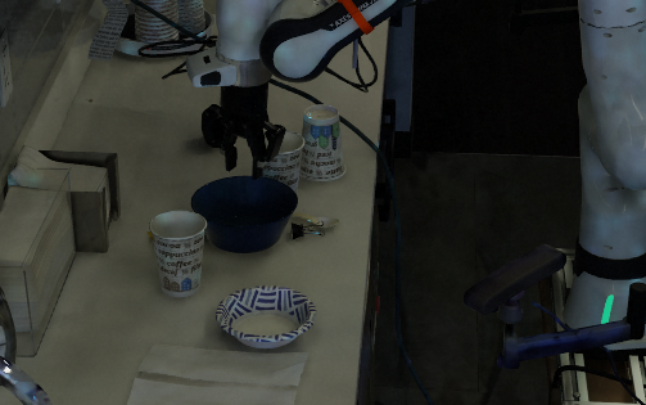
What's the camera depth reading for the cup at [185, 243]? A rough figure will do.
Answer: ~9 feet
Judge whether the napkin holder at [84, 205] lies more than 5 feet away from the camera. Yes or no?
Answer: yes
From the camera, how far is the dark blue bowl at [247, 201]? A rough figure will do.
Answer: ~9 feet
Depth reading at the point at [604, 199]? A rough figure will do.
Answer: ~9 feet
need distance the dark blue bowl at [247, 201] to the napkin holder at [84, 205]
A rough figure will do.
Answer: ~1 foot
